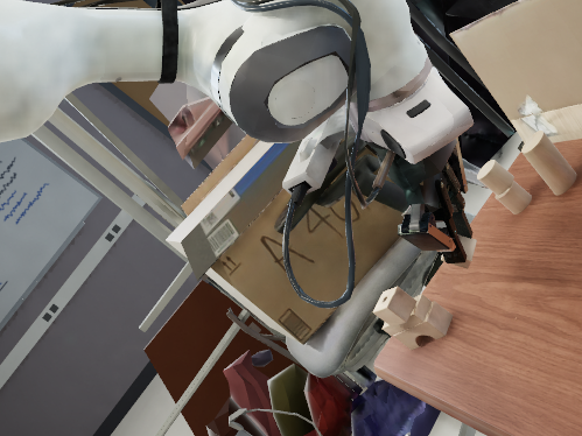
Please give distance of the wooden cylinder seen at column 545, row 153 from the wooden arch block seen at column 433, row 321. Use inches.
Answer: about 8.4 in
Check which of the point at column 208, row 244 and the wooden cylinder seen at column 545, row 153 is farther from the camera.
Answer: the point at column 208, row 244
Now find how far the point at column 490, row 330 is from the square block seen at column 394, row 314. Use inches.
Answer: about 4.3 in
